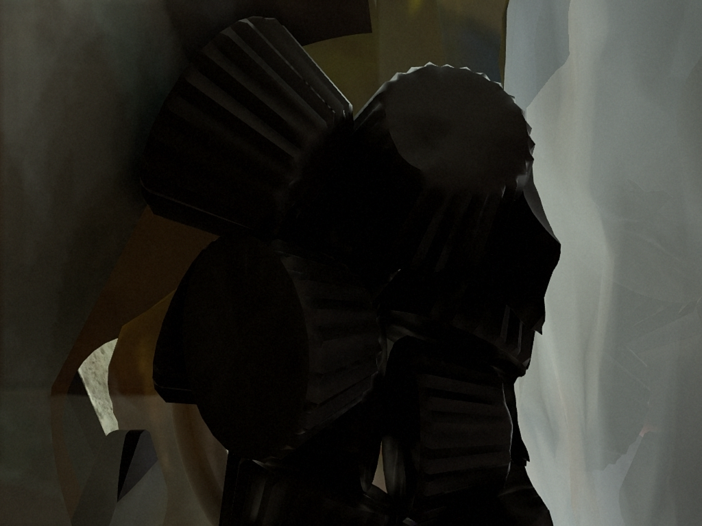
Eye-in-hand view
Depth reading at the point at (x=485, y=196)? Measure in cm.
8.0
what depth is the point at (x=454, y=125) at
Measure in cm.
8.3
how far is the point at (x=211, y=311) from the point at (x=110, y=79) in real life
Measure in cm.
3.4
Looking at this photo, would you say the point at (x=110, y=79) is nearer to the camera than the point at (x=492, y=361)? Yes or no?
yes
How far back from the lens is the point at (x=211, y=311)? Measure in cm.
8.6
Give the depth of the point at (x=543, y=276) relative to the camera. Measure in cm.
8.3
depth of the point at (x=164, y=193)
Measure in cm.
7.6
